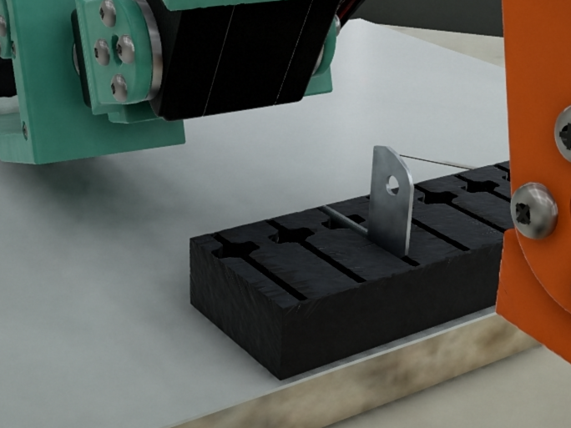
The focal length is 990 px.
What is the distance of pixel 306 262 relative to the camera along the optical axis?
8.34 inches

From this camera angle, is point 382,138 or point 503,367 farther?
point 382,138

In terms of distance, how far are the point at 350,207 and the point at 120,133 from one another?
0.061m

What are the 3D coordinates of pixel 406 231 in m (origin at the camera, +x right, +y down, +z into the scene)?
(0.026, 0.004, 0.212)

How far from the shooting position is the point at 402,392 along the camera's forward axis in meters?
0.222

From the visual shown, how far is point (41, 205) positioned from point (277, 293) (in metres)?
0.105

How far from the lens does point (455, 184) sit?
0.838 feet

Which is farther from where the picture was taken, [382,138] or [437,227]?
[382,138]

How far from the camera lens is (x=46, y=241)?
0.257 m

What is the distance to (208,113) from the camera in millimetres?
193

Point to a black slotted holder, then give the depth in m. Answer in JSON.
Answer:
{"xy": [330, 308], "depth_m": 0.200}

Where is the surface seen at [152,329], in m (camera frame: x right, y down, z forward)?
(-0.029, 0.025, 0.218)

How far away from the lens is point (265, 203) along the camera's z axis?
0.284 m

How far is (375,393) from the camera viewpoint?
0.711 ft

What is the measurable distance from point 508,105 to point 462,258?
0.130 metres

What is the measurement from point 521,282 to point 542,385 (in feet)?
0.463

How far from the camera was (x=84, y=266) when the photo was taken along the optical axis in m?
0.245
